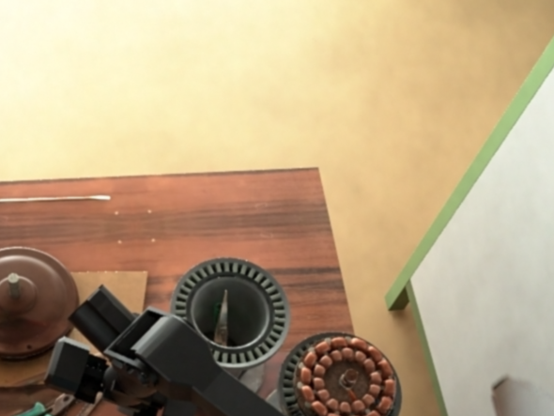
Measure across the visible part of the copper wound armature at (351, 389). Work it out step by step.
True span ≈ 12.6 cm
Opposite edges: (300, 357), (388, 413)
Span in the image = √((388 - 300)² + (413 - 357)²) = 104 px
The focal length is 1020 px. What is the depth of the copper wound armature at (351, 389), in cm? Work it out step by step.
Depth = focal length × true span / span in the image = 1020 × 12.6 / 104 = 123.6 cm
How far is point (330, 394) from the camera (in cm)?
125.2
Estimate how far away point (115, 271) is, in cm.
151.5
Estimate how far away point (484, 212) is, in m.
1.837
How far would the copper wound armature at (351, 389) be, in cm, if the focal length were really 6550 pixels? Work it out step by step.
Depth = focal length × true span / span in the image = 6550 × 12.6 / 104 = 793.6 cm
